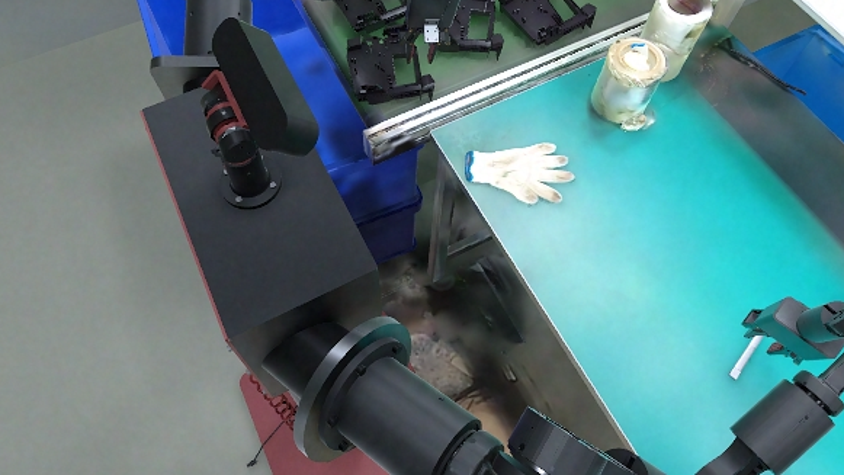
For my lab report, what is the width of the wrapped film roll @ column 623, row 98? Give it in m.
My estimate is 0.12 metres.
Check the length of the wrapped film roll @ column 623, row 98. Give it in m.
That's around 0.19 metres.
